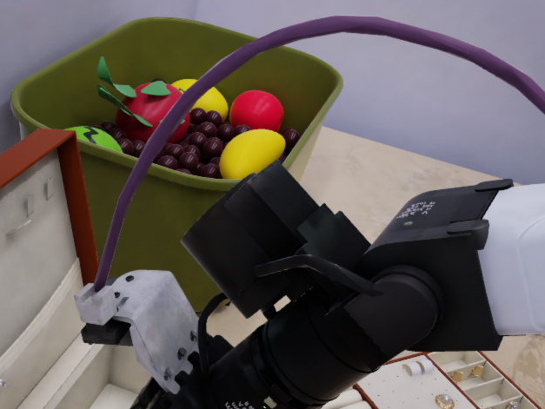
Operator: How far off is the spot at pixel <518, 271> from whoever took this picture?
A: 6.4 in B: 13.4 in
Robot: B
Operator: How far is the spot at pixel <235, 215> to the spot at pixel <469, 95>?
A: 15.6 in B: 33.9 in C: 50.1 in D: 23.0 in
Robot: B
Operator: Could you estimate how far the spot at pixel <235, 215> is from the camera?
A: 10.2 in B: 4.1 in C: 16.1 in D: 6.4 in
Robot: C
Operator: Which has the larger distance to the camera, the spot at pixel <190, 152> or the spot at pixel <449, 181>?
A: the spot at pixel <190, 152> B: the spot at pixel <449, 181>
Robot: B
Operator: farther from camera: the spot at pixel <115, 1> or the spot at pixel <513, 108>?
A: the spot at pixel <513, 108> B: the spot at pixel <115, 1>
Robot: A
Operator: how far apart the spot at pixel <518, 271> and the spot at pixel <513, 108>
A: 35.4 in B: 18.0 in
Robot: A
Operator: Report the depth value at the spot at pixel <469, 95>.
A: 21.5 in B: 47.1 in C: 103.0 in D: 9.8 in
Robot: B
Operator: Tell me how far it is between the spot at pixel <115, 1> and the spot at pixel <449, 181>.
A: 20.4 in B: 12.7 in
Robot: A
